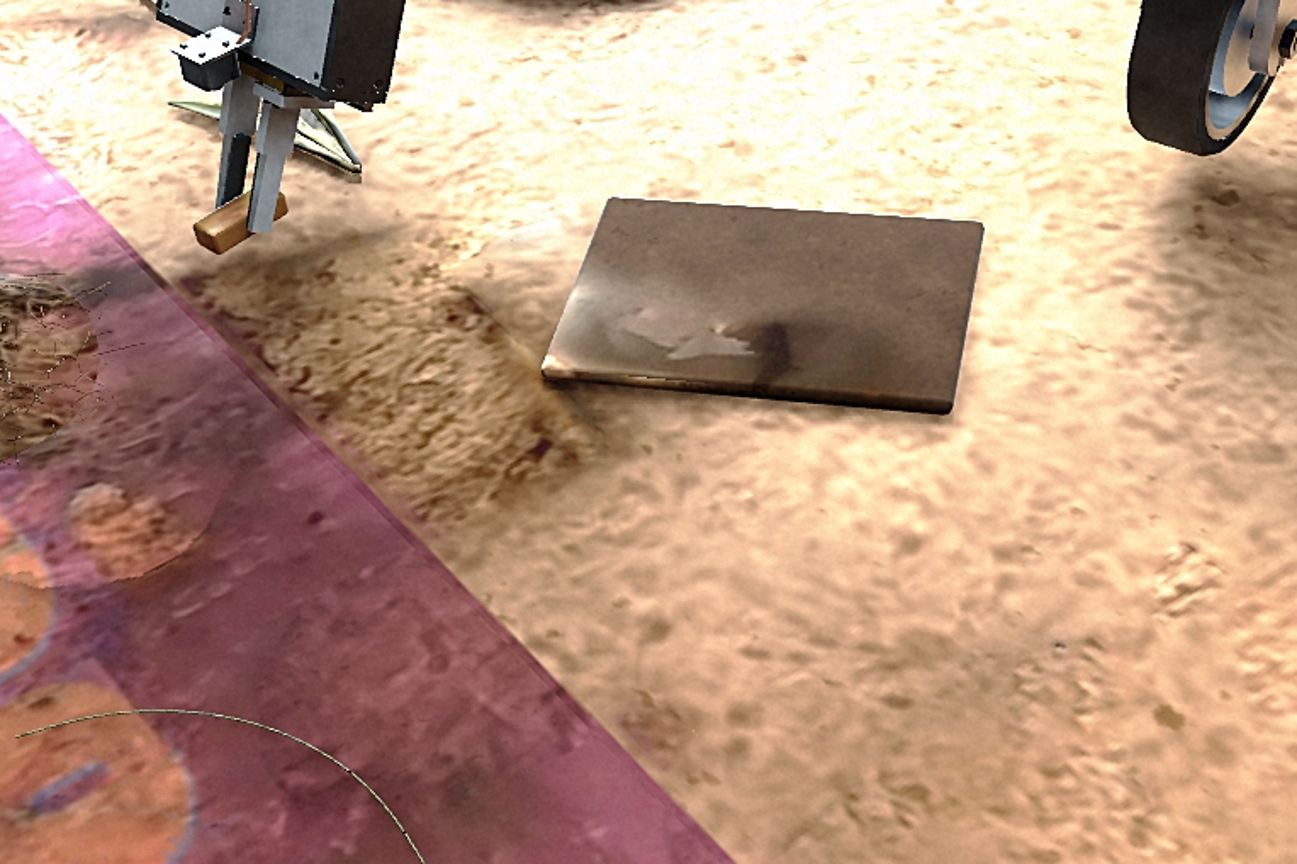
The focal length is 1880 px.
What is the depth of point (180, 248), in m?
1.20
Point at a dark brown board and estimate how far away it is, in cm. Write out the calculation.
Pixel: (890, 279)
Edges: (574, 283), (969, 318)
Span in the image = √((969 − 574)² + (318 − 283)²) = 397 px
Real span ≈ 23.4 cm
Depth = focal length × real span / span in the image = 1880 × 23.4 / 397 = 110.8 cm
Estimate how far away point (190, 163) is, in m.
1.26
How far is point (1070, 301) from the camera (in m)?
1.09
